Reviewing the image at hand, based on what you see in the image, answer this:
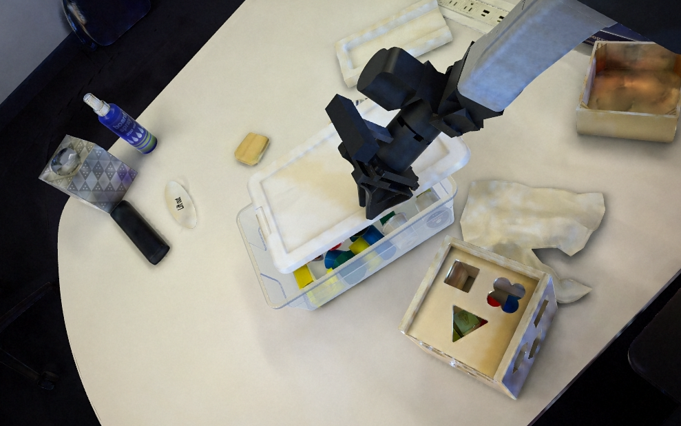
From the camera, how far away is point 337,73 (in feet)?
3.648

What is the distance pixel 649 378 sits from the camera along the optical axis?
537mm

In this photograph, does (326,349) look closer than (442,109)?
No

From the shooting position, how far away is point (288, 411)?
0.833 m

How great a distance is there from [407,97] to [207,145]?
68.0cm

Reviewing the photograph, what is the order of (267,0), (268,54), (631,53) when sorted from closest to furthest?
1. (631,53)
2. (268,54)
3. (267,0)

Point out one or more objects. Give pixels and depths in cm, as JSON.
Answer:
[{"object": "blue spray bottle", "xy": [118, 116], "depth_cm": 114.1}, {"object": "office chair", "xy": [4, 358], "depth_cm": 203.8}, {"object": "wooden shape sorter cube", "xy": [496, 353], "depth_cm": 62.4}, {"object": "small wooden box", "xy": [614, 104], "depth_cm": 83.7}, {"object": "black elongated bar", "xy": [125, 210], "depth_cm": 115.7}, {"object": "tissue box", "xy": [98, 173], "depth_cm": 114.2}]

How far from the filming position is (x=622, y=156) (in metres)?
0.800

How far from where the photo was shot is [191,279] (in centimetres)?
102.7

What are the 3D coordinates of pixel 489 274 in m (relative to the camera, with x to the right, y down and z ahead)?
(0.187, 0.078, 0.667)

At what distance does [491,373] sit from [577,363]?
165 millimetres

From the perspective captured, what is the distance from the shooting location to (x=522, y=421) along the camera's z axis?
2.299ft

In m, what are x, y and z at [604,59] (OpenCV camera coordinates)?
(0.424, -0.246, 0.852)

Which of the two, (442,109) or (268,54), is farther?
(268,54)

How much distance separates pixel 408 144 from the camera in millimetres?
651

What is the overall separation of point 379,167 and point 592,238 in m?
0.351

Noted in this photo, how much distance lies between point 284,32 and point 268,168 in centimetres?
48.7

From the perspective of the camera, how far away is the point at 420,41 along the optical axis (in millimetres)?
1023
